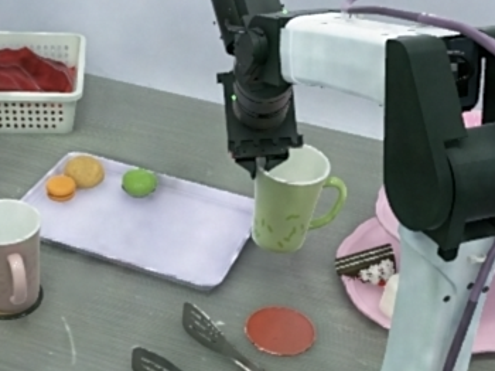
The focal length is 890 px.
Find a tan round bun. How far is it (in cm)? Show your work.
Position in the image: (75, 167)
Opposite edges: (72, 157), (97, 185)
Apparent size = sqrt((97 - 72)^2 + (185 - 157)^2) = 38 px
Real size: about 5.5 cm
Depth = focal length * real size / apparent size = 890 * 5.5 / 38 = 128.8 cm
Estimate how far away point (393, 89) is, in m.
0.577
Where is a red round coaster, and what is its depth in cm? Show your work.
Position in the image: (292, 340)
Opposite edges: (244, 331), (315, 331)
Apparent size = 315 - 244 = 71 px
Real size: about 8.3 cm
Depth = focal length * real size / apparent size = 890 * 8.3 / 71 = 104.0 cm
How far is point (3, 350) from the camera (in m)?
0.990
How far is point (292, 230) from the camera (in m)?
1.029
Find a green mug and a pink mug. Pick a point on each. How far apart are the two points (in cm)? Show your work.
Green mug: at (297, 190), depth: about 98.3 cm
Pink mug: at (3, 266), depth: about 98.3 cm
Difference in the image plane: about 33.8 cm
Depth difference = 98.3 - 98.3 = 0.0 cm
Distance = sqrt(difference in the image plane^2 + depth difference^2) = sqrt(33.8^2 + 0.0^2) = 33.8 cm
